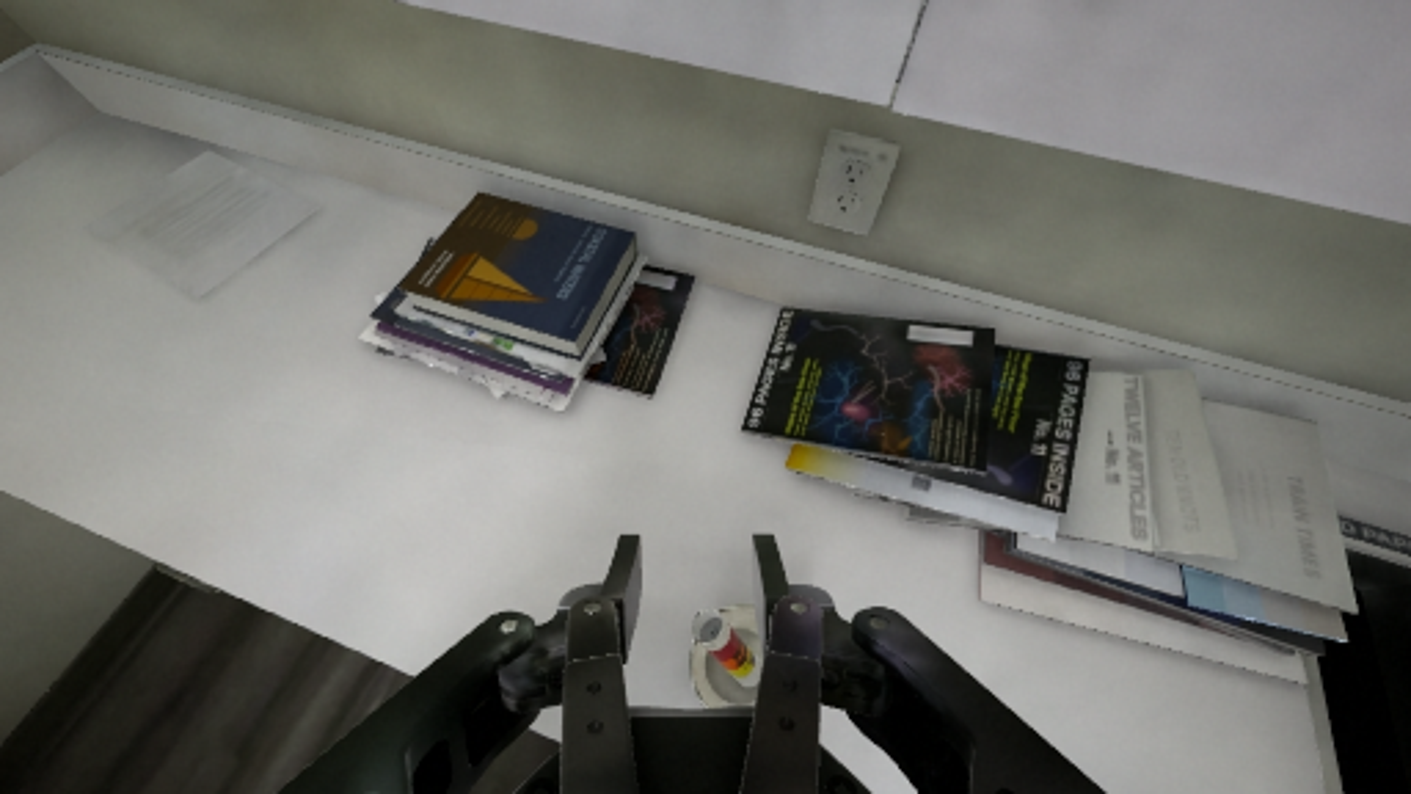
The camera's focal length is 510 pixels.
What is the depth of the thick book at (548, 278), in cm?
66.5
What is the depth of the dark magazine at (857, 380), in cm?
59.6
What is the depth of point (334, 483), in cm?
60.1
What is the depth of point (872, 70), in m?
0.161
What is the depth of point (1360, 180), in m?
0.142
